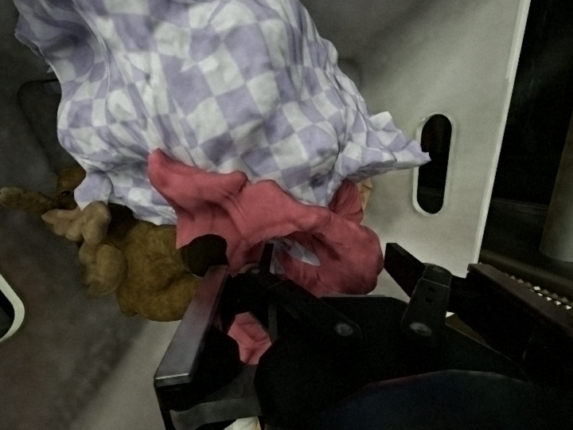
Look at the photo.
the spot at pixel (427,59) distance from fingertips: 0.198 meters.
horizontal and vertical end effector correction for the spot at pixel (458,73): 0.109 meters right, 0.139 meters up.
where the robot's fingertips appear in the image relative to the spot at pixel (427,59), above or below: Below.
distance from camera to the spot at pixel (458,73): 0.167 meters.
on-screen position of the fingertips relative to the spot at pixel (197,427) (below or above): Above.
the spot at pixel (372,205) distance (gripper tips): 0.174 meters.
